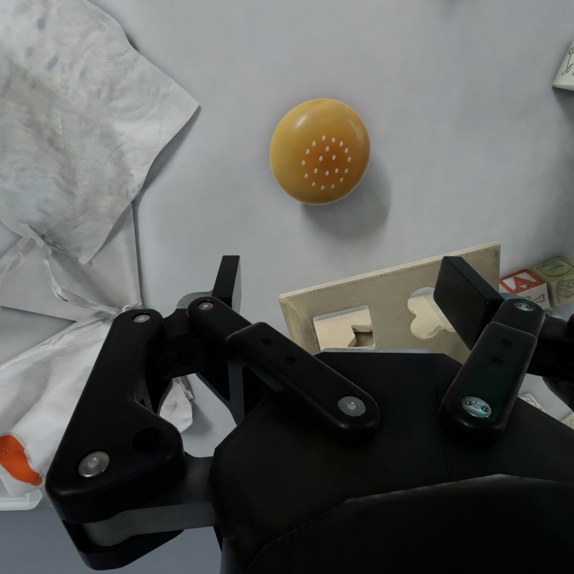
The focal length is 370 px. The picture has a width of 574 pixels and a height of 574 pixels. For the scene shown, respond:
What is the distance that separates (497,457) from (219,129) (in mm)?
284

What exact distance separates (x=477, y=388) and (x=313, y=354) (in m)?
0.162

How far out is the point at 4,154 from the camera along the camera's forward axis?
0.285m

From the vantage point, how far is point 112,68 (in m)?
0.261

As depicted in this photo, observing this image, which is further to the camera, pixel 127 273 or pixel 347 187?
pixel 127 273

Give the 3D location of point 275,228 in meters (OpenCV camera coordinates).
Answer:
(-0.011, -0.052, 0.334)

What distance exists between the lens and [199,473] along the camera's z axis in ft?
0.250

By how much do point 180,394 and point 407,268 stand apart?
12.14 inches

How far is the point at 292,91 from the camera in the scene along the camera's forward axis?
0.923 ft

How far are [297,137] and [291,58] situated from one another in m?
0.068

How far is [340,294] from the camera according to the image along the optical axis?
0.718 ft

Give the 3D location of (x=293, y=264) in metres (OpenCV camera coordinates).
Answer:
(0.006, -0.021, 0.353)

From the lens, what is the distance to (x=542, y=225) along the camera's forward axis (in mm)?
347

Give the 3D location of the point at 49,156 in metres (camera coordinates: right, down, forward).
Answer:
(-0.189, -0.103, 0.288)

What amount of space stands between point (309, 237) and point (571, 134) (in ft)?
0.740

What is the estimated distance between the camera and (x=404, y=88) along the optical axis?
0.285 m

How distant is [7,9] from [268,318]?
0.307 m

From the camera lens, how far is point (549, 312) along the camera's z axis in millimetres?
370

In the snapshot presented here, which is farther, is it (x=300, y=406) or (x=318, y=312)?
(x=318, y=312)

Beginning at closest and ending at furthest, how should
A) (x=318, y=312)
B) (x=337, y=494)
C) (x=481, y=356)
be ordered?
(x=337, y=494)
(x=481, y=356)
(x=318, y=312)

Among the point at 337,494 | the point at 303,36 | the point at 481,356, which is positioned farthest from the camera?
the point at 303,36

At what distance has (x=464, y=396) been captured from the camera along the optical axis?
80 millimetres

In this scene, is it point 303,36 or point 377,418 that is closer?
point 377,418
